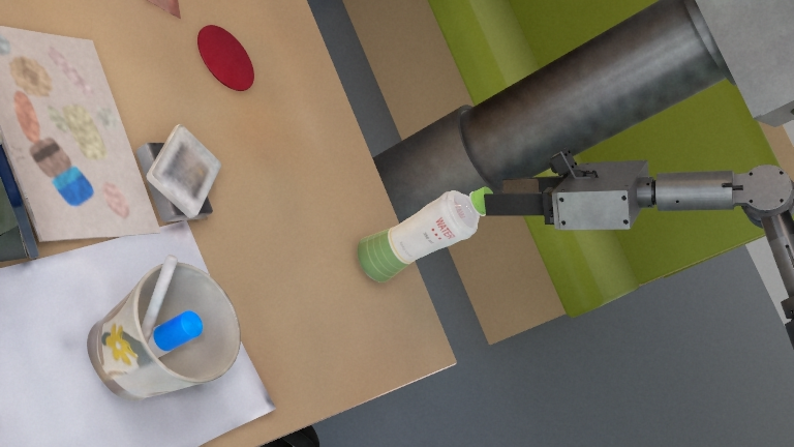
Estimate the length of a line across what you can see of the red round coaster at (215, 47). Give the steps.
Physical span ≈ 9.3 cm
Edge pixels: (204, 26), (246, 89)
Span in pixels = √((246 − 204)² + (89 − 26)²) = 76 px
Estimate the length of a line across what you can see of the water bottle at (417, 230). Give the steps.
Physical span ≈ 5.3 cm
Edge pixels: (410, 217), (430, 253)
Span in pixels = √((430 − 410)² + (253 − 217)²) = 41 px
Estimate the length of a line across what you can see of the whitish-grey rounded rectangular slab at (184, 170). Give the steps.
Physical span ≈ 6.7 cm
Edge pixels: (161, 149), (208, 192)
Span in pixels = √((208 − 161)² + (192 − 149)²) = 64 px
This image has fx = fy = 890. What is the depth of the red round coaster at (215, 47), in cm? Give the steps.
Depth = focal length × physical span ÷ span in pixels = 890 × 9.3 ÷ 76 = 108.9 cm
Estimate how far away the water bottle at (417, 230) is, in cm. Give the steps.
Depth = focal length × physical span ÷ span in pixels = 890 × 5.3 ÷ 41 = 115.0 cm
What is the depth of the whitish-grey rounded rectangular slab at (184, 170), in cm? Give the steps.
Depth = focal length × physical span ÷ span in pixels = 890 × 6.7 ÷ 64 = 93.2 cm
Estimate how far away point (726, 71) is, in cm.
114.5
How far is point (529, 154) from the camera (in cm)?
128.3
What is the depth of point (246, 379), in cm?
90.8
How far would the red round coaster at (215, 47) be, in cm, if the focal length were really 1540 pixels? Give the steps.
Depth = focal length × physical span ÷ span in pixels = 1540 × 9.3 ÷ 76 = 188.4 cm
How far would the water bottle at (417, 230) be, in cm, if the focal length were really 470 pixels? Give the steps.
Depth = focal length × physical span ÷ span in pixels = 470 × 5.3 ÷ 41 = 60.8 cm
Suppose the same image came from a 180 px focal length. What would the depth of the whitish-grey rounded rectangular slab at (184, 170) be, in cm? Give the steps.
Depth = focal length × physical span ÷ span in pixels = 180 × 6.7 ÷ 64 = 18.8 cm
